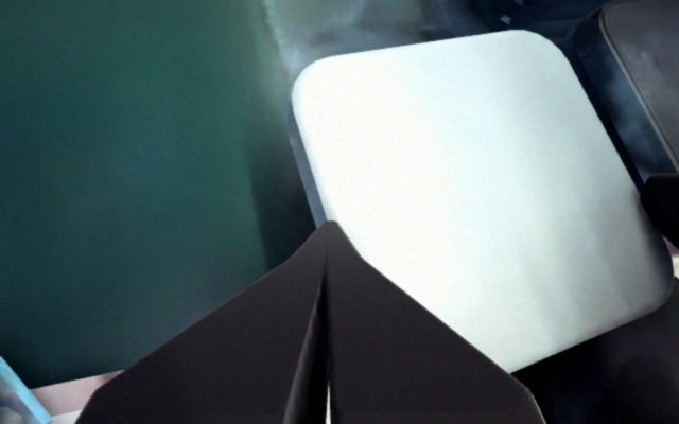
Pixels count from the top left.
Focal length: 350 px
As for the spot at pixel x=528, y=0 and the spot at pixel x=157, y=72, the farther away is the spot at pixel x=528, y=0.
Of the spot at pixel x=120, y=281 and the spot at pixel x=229, y=81, the camera is farther from the spot at pixel x=229, y=81.
The spot at pixel x=153, y=139 lies at roughly 6.2 inches from the camera.
From the lens, the spot at pixel x=623, y=32 is about 6.5 inches away.
